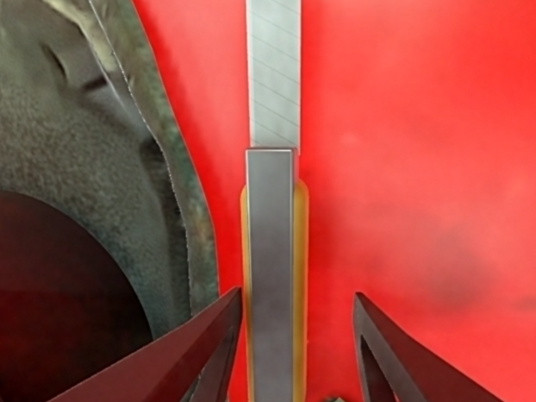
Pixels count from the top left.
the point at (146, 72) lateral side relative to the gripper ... Left
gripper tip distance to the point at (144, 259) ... 3in
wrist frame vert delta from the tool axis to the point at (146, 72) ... 3in up
